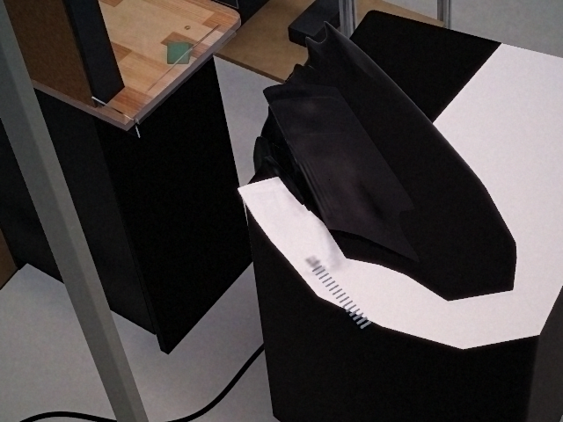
Q: Taking 80 cm as the threshold, is the spot at <438, 403> beyond it from the camera? Yes or no?
A: yes
Q: Need the farther of the spot at <470, 287> and the spot at <549, 403> from the camera.
A: the spot at <549, 403>
Q: what is distance of the black jacket at <392, 214> to the camera
Use centimeters.
A: approximately 136 cm
Q: Distance of the spot at <324, 54> from the lens? Use centimeters.
A: approximately 157 cm
Q: Range to the spot at <127, 61>? Use centimeters.
A: approximately 156 cm
Q: How far off is the spot at <296, 76> from whoever took this picture? Use centimeters.
A: approximately 153 cm
